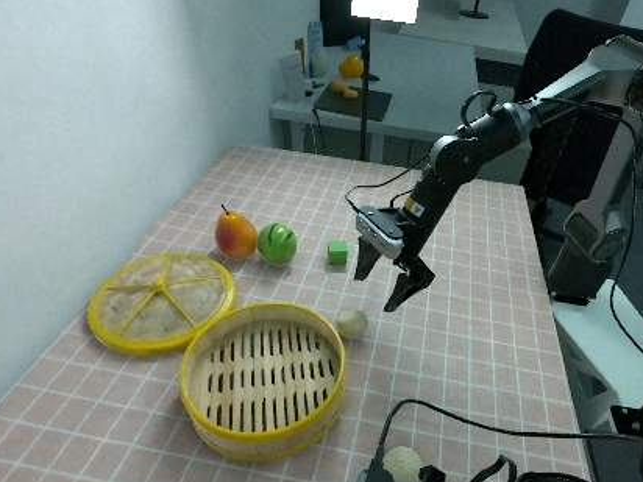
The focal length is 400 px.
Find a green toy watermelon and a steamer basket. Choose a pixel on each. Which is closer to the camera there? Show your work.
Green toy watermelon: at (272, 244), depth ≈ 72.0 cm
Steamer basket: at (189, 389), depth ≈ 54.5 cm
Compare the depths: 54.5 < 72.0
Answer: steamer basket
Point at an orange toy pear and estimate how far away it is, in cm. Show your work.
Position in the image: (230, 236)
Edges: (224, 255), (244, 217)
Size in pixels = sqrt((244 - 224)^2 + (255 - 217)^2) = 43 px
Actual size ≈ 8.0 cm
Distance = focal length * actual size / size in pixels = 400 * 8.0 / 43 = 74.4 cm
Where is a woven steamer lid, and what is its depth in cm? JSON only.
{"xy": [130, 318], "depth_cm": 61.6}
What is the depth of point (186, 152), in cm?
90.1
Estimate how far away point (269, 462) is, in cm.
51.6
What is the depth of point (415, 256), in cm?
59.4
